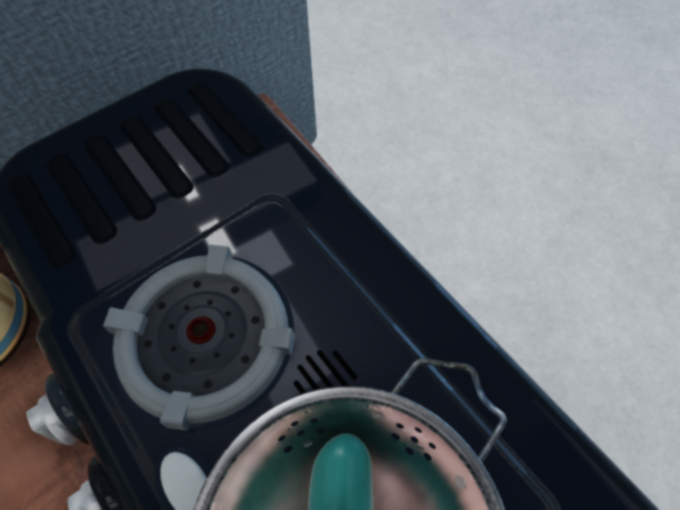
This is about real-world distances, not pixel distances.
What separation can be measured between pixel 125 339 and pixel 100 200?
90 millimetres

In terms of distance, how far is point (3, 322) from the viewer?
0.263 m

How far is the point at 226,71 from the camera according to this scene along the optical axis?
0.369m

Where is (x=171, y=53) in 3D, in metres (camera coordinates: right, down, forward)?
(-0.111, -0.133, 0.331)

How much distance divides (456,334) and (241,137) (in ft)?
0.538

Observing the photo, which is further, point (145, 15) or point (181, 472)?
point (145, 15)

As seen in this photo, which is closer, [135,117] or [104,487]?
[104,487]

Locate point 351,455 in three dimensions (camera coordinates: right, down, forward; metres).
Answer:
(0.004, 0.068, 0.169)

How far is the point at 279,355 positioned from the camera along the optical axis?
0.223 metres

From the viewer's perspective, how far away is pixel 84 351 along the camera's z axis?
23.2 centimetres

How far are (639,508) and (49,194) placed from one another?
31.9 cm

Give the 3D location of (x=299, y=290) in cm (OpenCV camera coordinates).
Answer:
(-2.0, 1.7, 24.4)

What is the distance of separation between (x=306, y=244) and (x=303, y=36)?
0.210 metres

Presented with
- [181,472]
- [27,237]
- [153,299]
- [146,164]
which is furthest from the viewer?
[146,164]

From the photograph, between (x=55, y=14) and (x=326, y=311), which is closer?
(x=326, y=311)

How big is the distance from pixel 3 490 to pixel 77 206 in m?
0.145

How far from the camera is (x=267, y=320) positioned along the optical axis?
230 mm

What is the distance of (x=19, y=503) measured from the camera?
0.241 m

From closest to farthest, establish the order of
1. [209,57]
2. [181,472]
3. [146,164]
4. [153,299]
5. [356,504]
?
[356,504] → [181,472] → [153,299] → [146,164] → [209,57]

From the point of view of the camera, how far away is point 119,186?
276 mm

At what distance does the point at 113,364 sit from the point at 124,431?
0.100ft

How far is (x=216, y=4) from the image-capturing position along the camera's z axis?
32.4 cm

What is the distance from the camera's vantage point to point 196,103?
30.7cm
